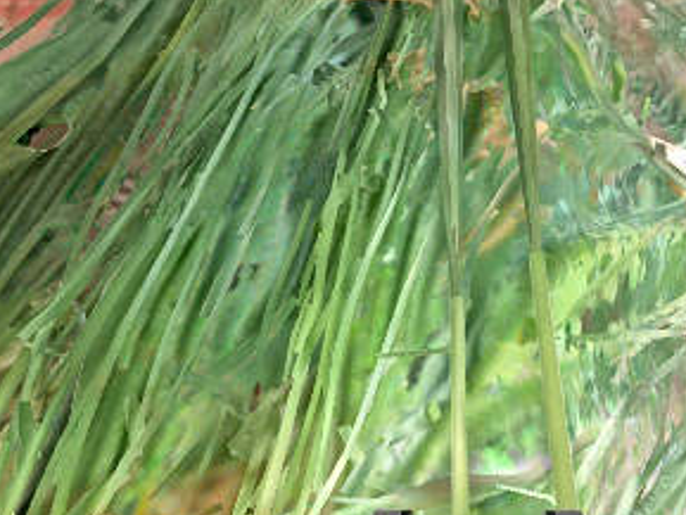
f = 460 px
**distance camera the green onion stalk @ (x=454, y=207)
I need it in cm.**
17.2 centimeters

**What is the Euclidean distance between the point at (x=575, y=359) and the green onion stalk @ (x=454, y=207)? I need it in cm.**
7.9 centimeters

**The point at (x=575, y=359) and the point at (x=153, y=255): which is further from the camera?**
The point at (x=153, y=255)

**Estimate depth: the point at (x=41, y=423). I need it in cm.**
20.2 centimeters

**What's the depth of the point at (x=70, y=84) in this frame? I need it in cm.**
34.5 centimeters

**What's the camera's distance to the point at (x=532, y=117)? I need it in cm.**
17.9 centimeters

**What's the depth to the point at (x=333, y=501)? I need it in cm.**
15.9 centimeters

